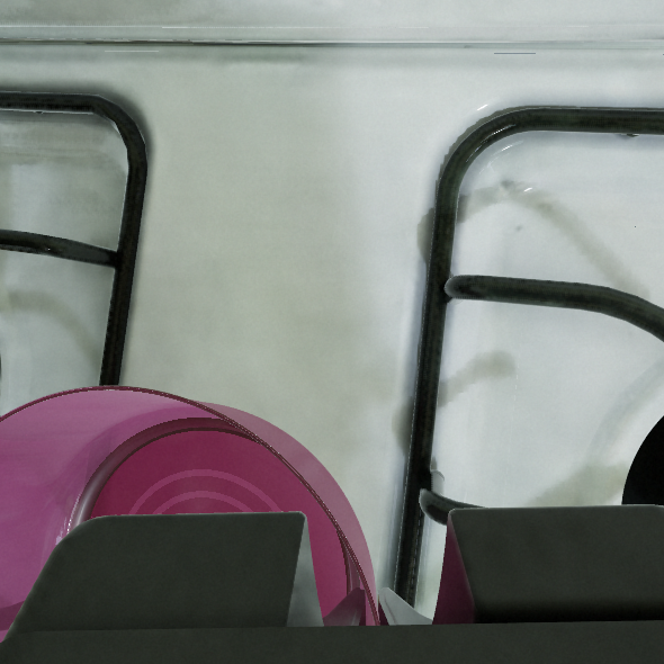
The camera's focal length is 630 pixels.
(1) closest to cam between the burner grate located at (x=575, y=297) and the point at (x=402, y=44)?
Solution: burner grate located at (x=575, y=297)
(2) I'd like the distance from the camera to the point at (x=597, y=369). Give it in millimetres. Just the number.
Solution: 198
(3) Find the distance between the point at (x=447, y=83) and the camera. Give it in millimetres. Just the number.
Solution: 188
